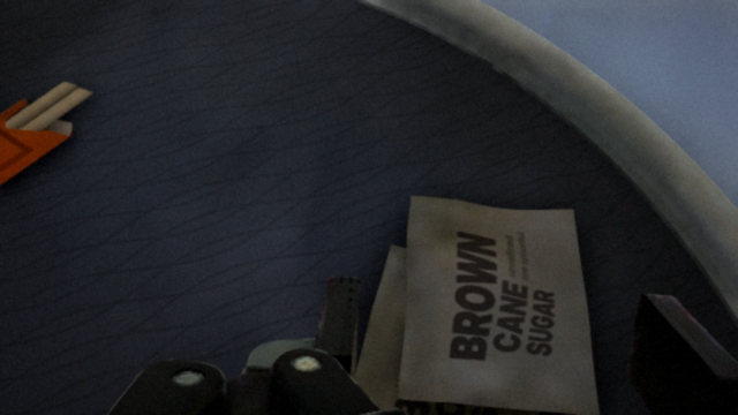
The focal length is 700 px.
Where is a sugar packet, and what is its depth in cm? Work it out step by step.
Location: (535, 346)
Edge pixels: (407, 300), (587, 310)
Span in the image = sqrt((587 - 407)^2 + (310 - 300)^2) = 180 px
Real span ≈ 4.9 cm
Distance from the camera = focal length * real span / span in the image = 700 * 4.9 / 180 = 19.1 cm
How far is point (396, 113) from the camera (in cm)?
23.5
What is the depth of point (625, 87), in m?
0.270
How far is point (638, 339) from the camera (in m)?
0.159
